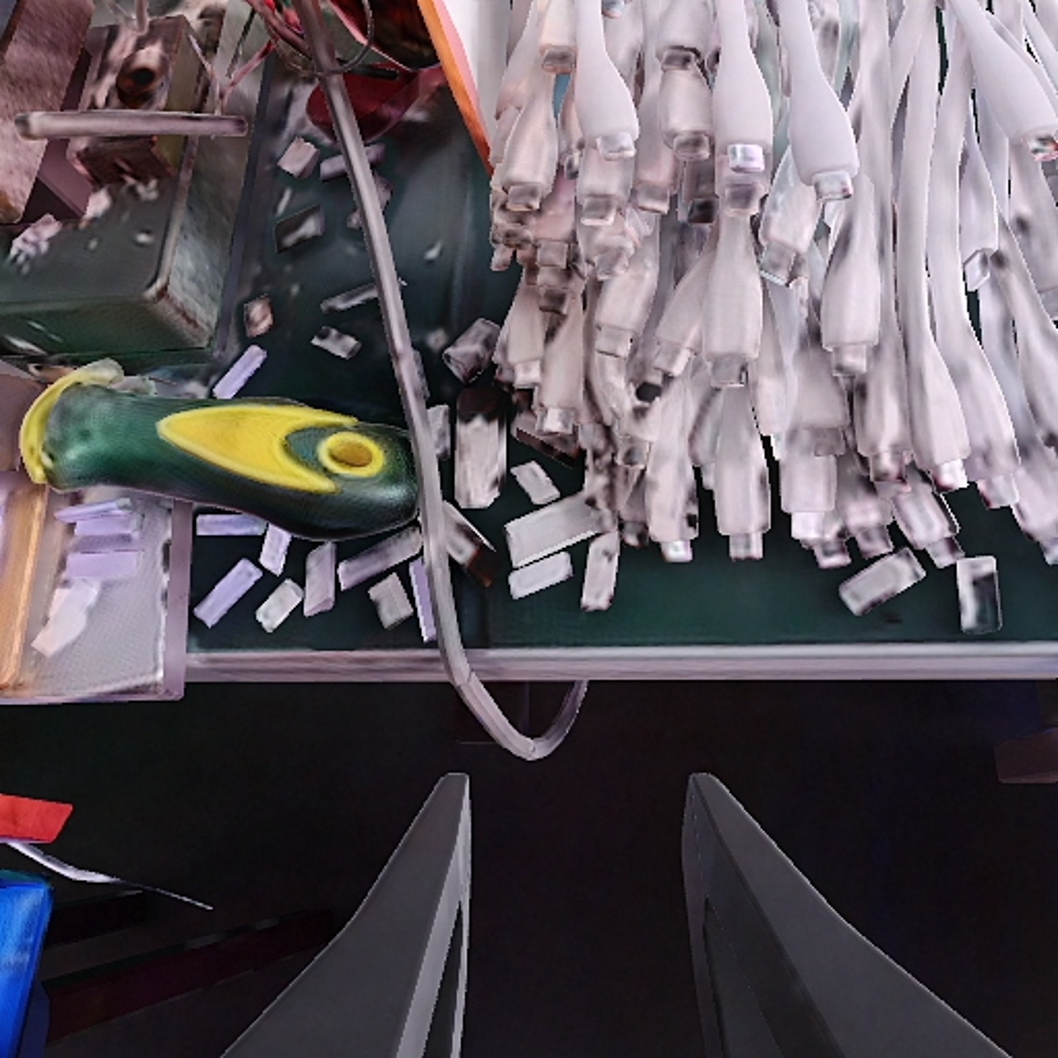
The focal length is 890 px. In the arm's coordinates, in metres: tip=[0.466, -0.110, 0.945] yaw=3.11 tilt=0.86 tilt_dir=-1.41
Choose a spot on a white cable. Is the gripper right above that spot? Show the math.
White cable: at (1030, 110)
Spot straight below the gripper: (714, 823)
Gap right in the picture ≈ 0.097 m
Gap up in the picture ≈ 0.152 m
Picture right, in the arm's axes = (cos(yaw), sin(yaw)) = (cos(3.11), sin(3.11)) = (-1.000, 0.032)
Picture up, in the arm's axes = (-sin(yaw), cos(yaw)) = (-0.032, -1.000)
Move = gap right × picture right + gap up × picture up = 0.097 × (-1.000, 0.032) + 0.152 × (-0.032, -1.000) = (-0.102, -0.149) m
New position = tip + move = (0.466, -0.110) + (-0.102, -0.149) = (0.364, -0.259) m
Length of the move = √((-0.102)² + (-0.149)²) = 0.181 m
Lined up (within 0.02 m)? 0.181 ≥ 0.02, so no
